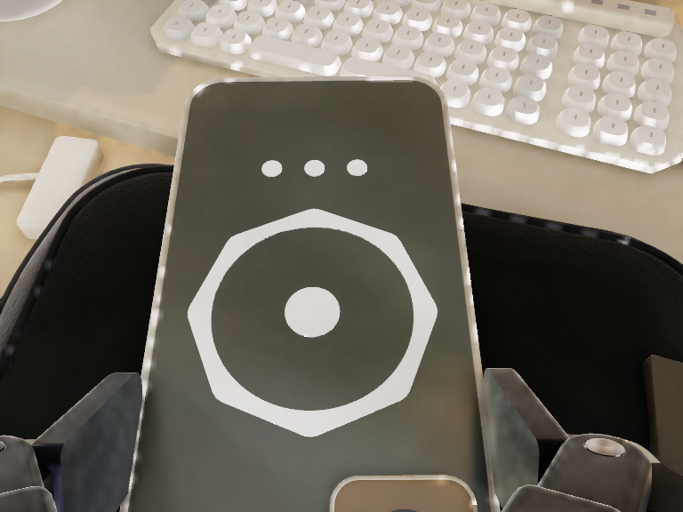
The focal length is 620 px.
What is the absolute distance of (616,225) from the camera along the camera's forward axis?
10.62 inches

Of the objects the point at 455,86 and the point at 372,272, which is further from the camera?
the point at 455,86

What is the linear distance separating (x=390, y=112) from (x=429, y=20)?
0.194 m

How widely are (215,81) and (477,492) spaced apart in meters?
0.127

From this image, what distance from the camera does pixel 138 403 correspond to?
0.421 ft

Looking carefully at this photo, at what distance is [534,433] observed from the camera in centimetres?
9.7

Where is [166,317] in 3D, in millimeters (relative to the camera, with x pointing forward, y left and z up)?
(140, 40, -14)

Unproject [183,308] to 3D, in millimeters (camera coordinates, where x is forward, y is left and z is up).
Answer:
(141, 36, -12)

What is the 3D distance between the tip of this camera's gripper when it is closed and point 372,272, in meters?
0.032

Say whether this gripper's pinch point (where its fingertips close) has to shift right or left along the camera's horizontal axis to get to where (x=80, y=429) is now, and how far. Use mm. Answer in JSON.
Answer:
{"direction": "left", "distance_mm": 36}

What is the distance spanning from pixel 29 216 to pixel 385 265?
0.203 metres

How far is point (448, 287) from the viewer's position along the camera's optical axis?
0.143m

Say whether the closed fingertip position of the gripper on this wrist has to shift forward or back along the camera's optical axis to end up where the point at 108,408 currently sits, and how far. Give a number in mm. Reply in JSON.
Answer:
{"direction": "back", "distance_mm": 27}

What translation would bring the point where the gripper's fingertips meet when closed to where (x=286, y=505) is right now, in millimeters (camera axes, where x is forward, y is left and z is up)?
(-19, 4, -16)

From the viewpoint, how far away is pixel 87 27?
35.1 cm

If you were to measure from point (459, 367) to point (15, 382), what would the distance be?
0.130m

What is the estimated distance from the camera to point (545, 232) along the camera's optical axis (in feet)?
0.673

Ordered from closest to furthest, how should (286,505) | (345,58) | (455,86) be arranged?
(286,505)
(455,86)
(345,58)

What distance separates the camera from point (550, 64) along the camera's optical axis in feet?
1.040

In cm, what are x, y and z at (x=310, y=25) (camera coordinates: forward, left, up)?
(33.5, 1.7, 12.5)

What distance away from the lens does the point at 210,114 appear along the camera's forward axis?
17.1cm

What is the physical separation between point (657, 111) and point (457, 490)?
0.803 feet

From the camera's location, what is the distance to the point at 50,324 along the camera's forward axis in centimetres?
18.8

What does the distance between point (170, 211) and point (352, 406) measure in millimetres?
67

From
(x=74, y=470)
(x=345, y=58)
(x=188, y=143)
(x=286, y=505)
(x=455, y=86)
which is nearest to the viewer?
(x=74, y=470)

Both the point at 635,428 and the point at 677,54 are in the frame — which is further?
the point at 677,54
